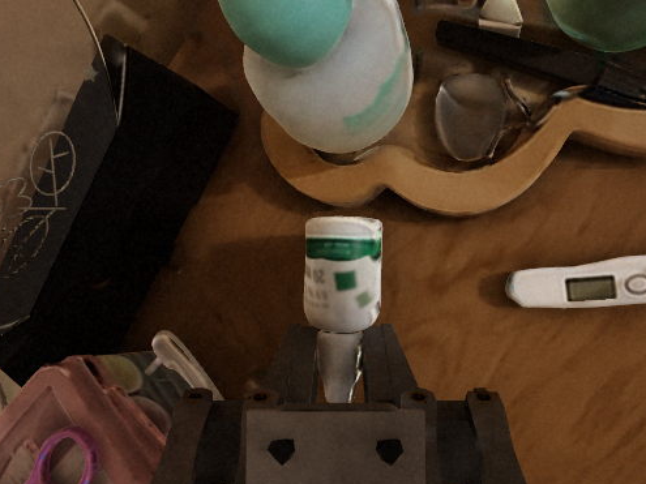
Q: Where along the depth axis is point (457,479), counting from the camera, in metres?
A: Approximately 0.141 metres
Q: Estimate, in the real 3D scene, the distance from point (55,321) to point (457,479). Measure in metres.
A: Approximately 0.191 metres
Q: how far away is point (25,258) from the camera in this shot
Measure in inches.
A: Approximately 8.7 inches
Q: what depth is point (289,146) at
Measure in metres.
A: Approximately 0.231 metres
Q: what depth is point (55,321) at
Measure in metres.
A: Approximately 0.231 metres
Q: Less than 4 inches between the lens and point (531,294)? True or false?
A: False
